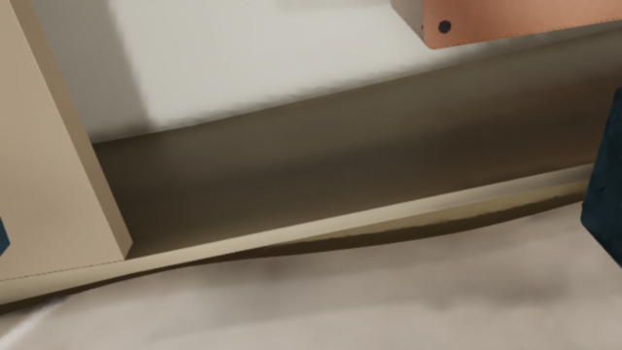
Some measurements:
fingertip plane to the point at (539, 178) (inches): 13.0
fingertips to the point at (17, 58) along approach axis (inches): 13.3
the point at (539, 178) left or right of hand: right
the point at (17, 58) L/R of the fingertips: left
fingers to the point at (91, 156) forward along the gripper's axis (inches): 14.1
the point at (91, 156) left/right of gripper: left
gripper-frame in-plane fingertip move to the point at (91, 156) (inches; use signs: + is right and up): (-7.3, -6.8)
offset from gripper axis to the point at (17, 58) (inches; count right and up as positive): (-8.6, -3.0)
